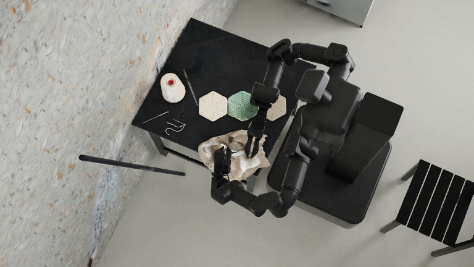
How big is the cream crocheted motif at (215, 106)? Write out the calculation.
Real size: about 15.3 cm
Opposite edges: (198, 106), (226, 106)
Size in pixels = 226 - 198 = 28 px
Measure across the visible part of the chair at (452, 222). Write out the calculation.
Real size: about 40.1 cm
Opposite edges: (452, 181), (452, 252)
Size in pixels = 252 - 181 = 71 px
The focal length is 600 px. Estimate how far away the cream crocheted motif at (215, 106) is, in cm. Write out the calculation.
Depth = focal length * real size / size in pixels = 600 * 15.3 / 28 = 327.9 cm
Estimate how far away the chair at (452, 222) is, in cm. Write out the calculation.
Depth = focal length * real size / size in pixels = 600 * 40.1 / 71 = 338.9 cm
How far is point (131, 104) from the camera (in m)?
3.133
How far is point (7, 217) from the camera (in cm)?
233.2
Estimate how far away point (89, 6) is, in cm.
222.6
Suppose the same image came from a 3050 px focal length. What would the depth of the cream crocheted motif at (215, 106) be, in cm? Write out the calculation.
Depth = focal length * real size / size in pixels = 3050 * 15.3 / 28 = 1666.6 cm
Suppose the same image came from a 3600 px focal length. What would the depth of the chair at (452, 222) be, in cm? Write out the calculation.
Depth = focal length * real size / size in pixels = 3600 * 40.1 / 71 = 2033.2 cm
